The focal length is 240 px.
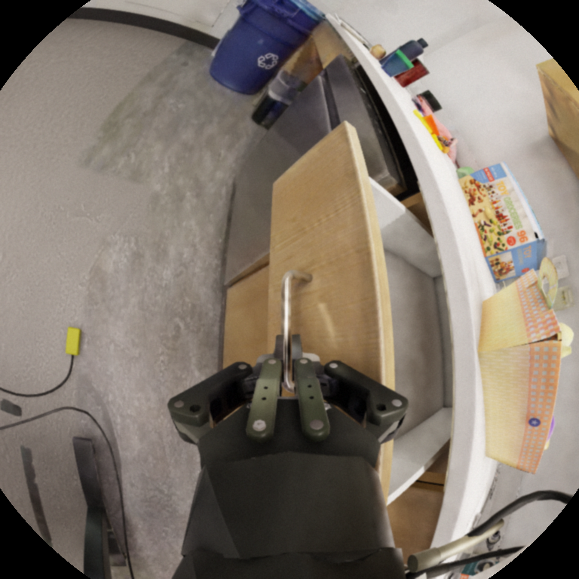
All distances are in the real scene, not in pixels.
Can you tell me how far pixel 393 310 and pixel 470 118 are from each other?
1.10 m

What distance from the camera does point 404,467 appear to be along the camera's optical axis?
0.23m

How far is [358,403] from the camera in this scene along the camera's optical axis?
0.429ft

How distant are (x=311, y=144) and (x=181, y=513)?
1.35m

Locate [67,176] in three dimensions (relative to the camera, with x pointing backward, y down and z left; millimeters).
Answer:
(-624, -473, 926)

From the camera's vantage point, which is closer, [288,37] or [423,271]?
[423,271]

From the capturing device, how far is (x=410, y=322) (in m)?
0.45

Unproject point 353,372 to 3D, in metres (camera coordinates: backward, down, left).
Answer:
(-0.136, 0.050, -0.039)

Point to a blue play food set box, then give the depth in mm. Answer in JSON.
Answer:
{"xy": [515, 253], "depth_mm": 419}

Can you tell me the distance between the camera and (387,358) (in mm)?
156

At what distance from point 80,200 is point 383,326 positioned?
43.20 inches

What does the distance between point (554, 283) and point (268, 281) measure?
602mm

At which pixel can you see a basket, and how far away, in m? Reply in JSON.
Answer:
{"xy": [530, 399], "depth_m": 0.156}

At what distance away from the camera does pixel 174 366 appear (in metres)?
0.79

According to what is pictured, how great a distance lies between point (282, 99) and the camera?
45.01 inches

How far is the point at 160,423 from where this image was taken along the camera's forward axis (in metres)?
0.69

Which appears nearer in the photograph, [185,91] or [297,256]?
[297,256]

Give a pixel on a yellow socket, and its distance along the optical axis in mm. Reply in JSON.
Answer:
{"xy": [71, 345], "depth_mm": 545}

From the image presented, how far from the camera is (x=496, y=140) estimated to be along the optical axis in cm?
61.0
